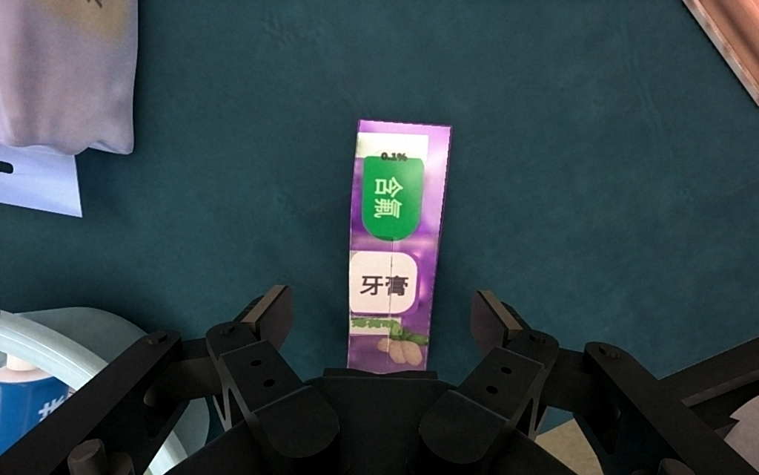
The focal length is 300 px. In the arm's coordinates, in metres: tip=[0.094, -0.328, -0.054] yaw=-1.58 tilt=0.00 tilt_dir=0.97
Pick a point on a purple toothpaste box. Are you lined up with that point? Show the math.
Purple toothpaste box: at (379, 225)
Where the gripper would land: (382, 273)
Offset right in the image: about -0.003 m
Offset up in the image: about 0.031 m
Image right, in the arm's axes = (cos(yaw), sin(yaw)) = (cos(-1.58), sin(-1.58)) = (-0.009, -1.000)
Image up, in the arm's axes = (-sin(yaw), cos(yaw)) = (1.000, -0.009)
Move = offset right * image right + offset up * image up = -0.003 * (-0.009, -1.000) + 0.031 * (1.000, -0.009) = (0.031, 0.003) m
Target = tip + move = (0.094, -0.328) + (0.031, 0.003) = (0.125, -0.325) m
Distance to move = sqrt(0.031^2 + 0.003^2) = 0.031 m
Lined up (within 0.02 m)? 0.031 >= 0.02, so no
